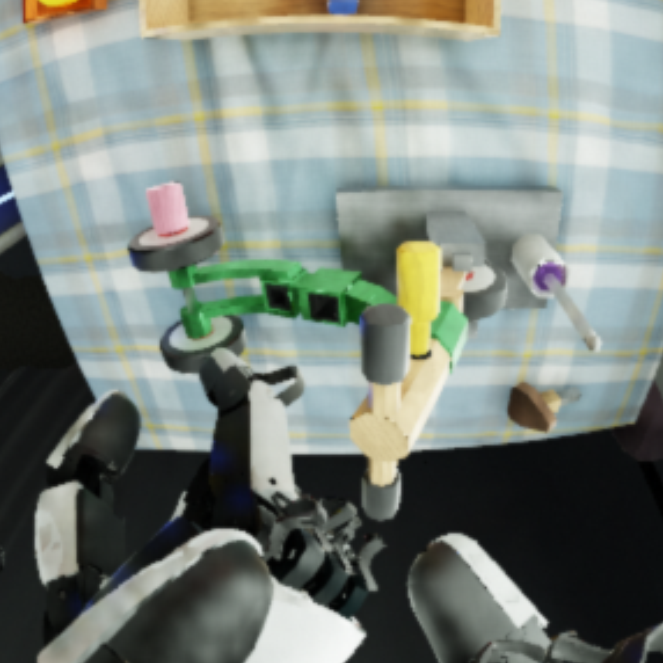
Taking the yellow stemmed cylinder at (x=416, y=302) as the closer one, how much farther is the wheel at (x=158, y=249)? No need to be exact.
Answer:
The wheel at (x=158, y=249) is farther by 6 centimetres.
Taking the handlebar at (x=385, y=369) as the closer one, how much farther is the surface at (x=552, y=119)? No need to be exact.
Answer:
The surface at (x=552, y=119) is farther by 10 centimetres.
Taking the surface at (x=117, y=420) as the closer one, how much farther is the seat at (x=529, y=413)? No need to be exact.
Answer:
The seat at (x=529, y=413) is farther by 15 centimetres.
Taking the surface at (x=404, y=346) as the closer one, how much farther is the surface at (x=406, y=200)? No need to be exact.
Answer:
The surface at (x=406, y=200) is farther by 13 centimetres.
